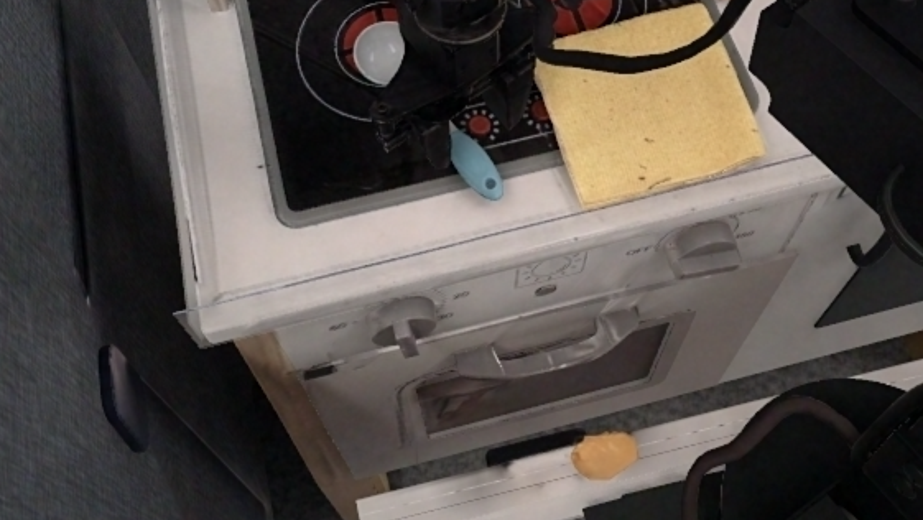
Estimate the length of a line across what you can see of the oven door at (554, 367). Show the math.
True size ≈ 33.4 cm
Opposite edges: (324, 425), (759, 316)
Apparent size = sqrt((759 - 324)^2 + (425 - 316)^2) = 448 px
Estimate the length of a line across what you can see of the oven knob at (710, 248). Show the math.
True size ≈ 4.0 cm
Opposite edges: (668, 261), (735, 241)
Apparent size = sqrt((735 - 668)^2 + (261 - 241)^2) = 70 px
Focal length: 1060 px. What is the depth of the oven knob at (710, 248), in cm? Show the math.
Depth = focal length * true size / apparent size = 1060 * 4.0 / 70 = 60.6 cm
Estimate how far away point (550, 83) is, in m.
0.596
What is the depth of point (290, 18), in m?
0.641
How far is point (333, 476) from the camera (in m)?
0.921
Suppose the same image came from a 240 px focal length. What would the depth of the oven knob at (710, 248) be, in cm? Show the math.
Depth = focal length * true size / apparent size = 240 * 4.0 / 70 = 13.7 cm
